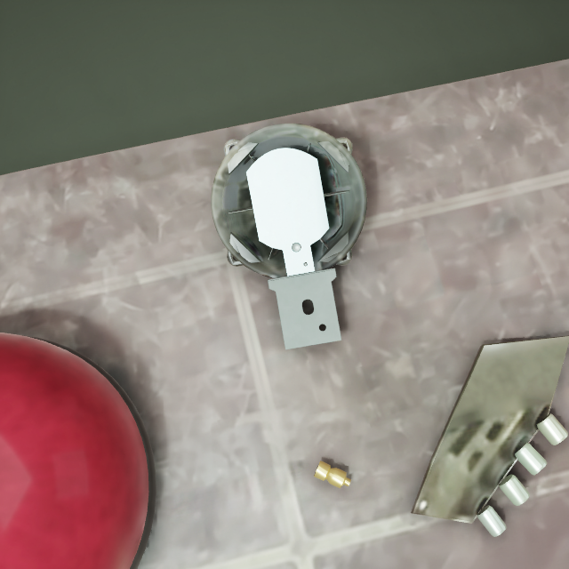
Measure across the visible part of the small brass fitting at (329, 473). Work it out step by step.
Real size ≈ 1.8 cm
Edge pixels: (316, 468), (350, 483)
Size in pixels = √((350 − 316)² + (483 − 468)²) = 37 px
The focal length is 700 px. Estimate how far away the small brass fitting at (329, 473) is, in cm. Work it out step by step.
Distance = focal length × real size ÷ size in pixels = 700 × 1.8 ÷ 37 = 34.1 cm
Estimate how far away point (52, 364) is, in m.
0.311
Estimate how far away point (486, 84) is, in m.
0.408
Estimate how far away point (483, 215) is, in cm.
38.5
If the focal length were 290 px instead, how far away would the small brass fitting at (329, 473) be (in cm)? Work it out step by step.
Distance = focal length × real size ÷ size in pixels = 290 × 1.8 ÷ 37 = 14.1 cm
